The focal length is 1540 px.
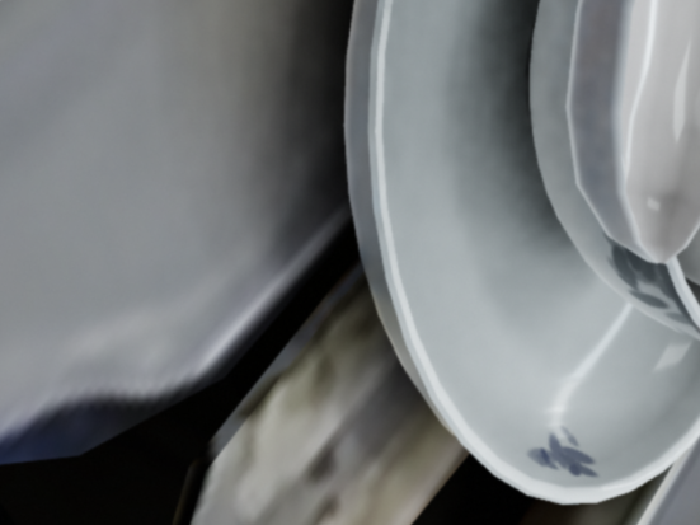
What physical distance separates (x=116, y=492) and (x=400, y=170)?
4.98 inches

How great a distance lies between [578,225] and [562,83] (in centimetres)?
2.8

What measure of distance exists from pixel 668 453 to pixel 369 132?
11.8 centimetres

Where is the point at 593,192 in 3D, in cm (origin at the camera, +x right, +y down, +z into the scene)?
(3.3, -0.9, 20.4)

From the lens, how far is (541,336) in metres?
0.312

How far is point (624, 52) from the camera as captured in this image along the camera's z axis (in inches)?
7.61

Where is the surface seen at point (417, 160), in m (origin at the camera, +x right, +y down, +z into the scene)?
(0.012, -0.018, 0.277)

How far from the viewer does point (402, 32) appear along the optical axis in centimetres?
27.0

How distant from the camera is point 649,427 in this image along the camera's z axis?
0.325 meters

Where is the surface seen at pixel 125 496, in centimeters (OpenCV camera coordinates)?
(-5.1, 5.3, 35.8)

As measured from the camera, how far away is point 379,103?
23.9 centimetres

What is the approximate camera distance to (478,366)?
0.964 feet

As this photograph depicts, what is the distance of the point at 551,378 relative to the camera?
31.4 cm

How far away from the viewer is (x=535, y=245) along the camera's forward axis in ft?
1.013

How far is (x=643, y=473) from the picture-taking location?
0.311m
